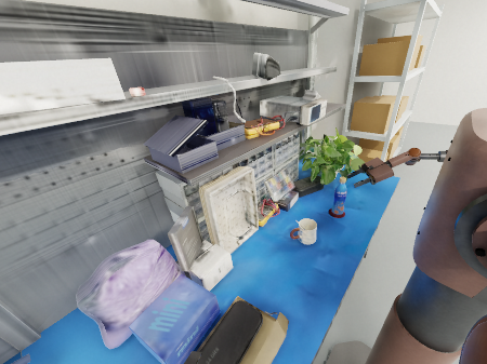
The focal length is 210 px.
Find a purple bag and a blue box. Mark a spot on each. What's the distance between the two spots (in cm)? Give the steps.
Purple bag: pixel (126, 294), depth ≈ 58.9 cm
Blue box: pixel (172, 328), depth ≈ 58.2 cm
Difference across the image ≈ 16.6 cm
Depth difference = 58.9 - 58.2 = 0.7 cm
Total distance = √(difference across the image² + depth difference²) = √(16.6² + 0.7²) = 16.6 cm
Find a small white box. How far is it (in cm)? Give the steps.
Location: (218, 257)
Edge pixels: (200, 256), (222, 278)
Apparent span = √((222 - 200)² + (278 - 256)²) = 31 px
True span ≈ 12.5 cm
Distance = focal length × true span / apparent span = 210 × 12.5 / 31 = 84.7 cm
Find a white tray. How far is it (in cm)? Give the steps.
Location: (231, 207)
Edge pixels: (225, 172), (234, 251)
Apparent span = √((234 - 225)² + (251 - 172)²) = 80 px
True span ≈ 36.5 cm
Distance = focal length × true span / apparent span = 210 × 36.5 / 80 = 95.8 cm
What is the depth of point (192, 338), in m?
0.598
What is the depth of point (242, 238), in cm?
99.0
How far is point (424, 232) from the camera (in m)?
0.421
